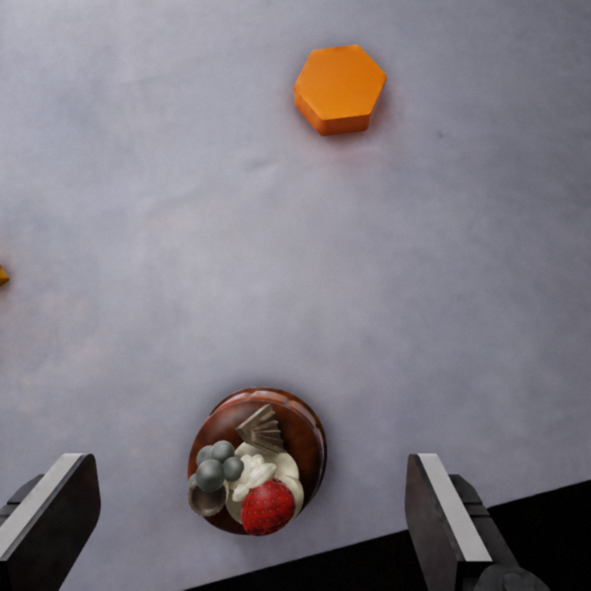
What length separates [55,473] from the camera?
0.357ft

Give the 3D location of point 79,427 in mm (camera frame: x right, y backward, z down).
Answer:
(-110, -225, 67)

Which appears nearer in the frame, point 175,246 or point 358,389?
point 358,389

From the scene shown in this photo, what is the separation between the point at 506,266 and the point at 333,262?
9.2 cm

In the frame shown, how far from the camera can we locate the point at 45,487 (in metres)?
0.104

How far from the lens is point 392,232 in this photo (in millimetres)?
243

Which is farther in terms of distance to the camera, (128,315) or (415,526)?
(128,315)

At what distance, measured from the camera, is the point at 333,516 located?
211 millimetres

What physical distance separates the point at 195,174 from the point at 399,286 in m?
0.132

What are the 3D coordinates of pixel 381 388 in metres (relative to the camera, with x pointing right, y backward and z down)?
(0.043, -0.224, 0.047)

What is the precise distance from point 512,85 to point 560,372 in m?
0.166

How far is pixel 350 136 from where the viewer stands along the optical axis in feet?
0.843

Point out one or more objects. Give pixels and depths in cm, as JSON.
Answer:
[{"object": "chocolate cake", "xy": [249, 476], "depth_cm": 15.5}, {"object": "orange hexagon", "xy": [334, 92], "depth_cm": 24.5}]

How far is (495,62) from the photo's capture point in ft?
0.868

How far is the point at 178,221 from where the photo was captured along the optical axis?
249mm

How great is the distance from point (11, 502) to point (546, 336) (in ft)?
0.764

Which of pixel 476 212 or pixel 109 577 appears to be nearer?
pixel 109 577

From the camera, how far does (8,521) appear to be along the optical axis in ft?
0.307
